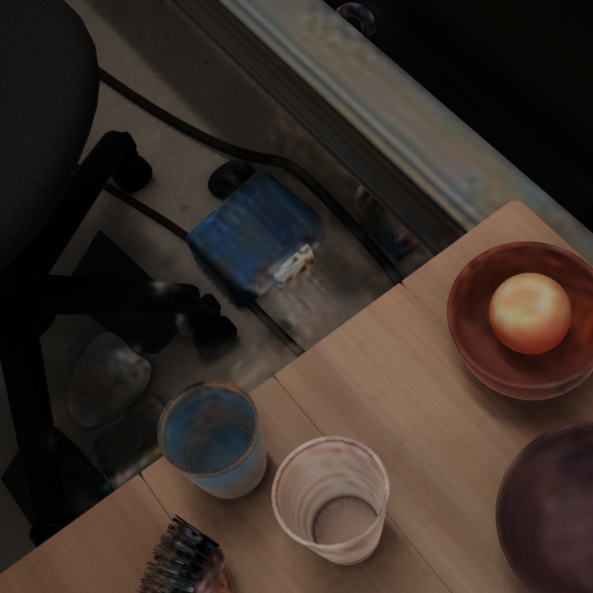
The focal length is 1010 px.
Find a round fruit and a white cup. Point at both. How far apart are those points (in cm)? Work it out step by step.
Round fruit: pixel (525, 324), depth ≈ 86.1 cm
White cup: pixel (346, 527), depth ≈ 85.2 cm
Gap in the image plane ≈ 22.8 cm
Depth gap = 86.1 - 85.2 = 0.9 cm
Straight-line distance = √(gap in the image plane² + depth gap²) = √(22.8² + 0.9²) = 22.8 cm
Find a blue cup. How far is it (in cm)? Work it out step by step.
Pixel: (202, 442)
Edges: (172, 397), (264, 474)
Size in the image = √((264 - 172)² + (474 - 397)²) = 120 px
Physical size ≈ 10.5 cm
Distance from the camera = focal length × physical size / size in the image = 1010 × 10.5 / 120 = 88.4 cm
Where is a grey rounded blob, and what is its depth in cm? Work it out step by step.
Pixel: (100, 365)
Edges: (73, 419), (131, 349)
Size in the image = √((131 - 73)² + (419 - 349)²) = 91 px
Physical size ≈ 12.6 cm
Distance from the camera = focal length × physical size / size in the image = 1010 × 12.6 / 91 = 139.8 cm
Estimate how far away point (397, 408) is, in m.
0.907
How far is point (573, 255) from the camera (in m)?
0.898
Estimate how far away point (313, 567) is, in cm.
84.1
